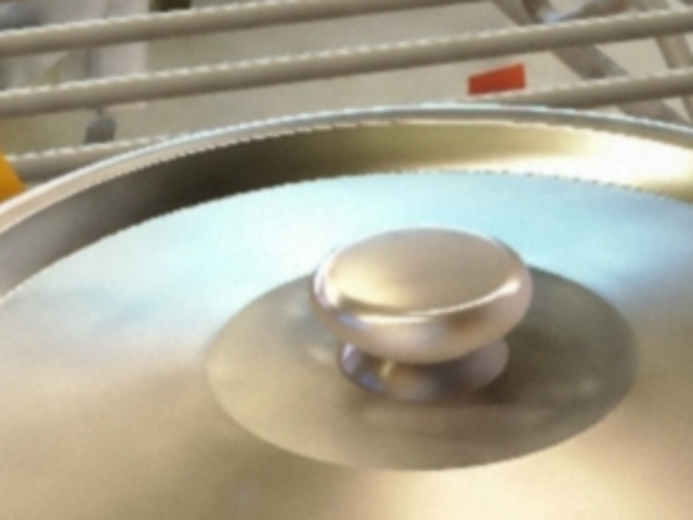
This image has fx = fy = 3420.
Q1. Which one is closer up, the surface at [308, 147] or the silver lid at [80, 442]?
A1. the silver lid at [80, 442]

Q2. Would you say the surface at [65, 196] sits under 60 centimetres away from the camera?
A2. yes

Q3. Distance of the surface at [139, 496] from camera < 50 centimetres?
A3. yes

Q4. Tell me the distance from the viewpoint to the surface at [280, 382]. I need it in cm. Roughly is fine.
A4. 27 centimetres

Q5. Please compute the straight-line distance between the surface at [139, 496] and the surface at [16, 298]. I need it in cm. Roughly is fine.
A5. 4 centimetres

